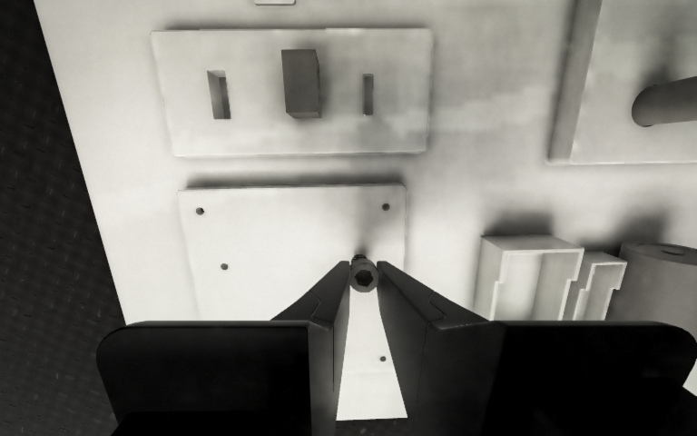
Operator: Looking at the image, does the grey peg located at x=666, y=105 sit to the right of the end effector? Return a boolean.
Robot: True
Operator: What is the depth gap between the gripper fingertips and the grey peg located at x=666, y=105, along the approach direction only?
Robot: Around 5 millimeters to go.
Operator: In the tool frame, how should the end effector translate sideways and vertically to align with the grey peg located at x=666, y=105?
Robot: Go 119 millimeters right and 69 millimeters up.
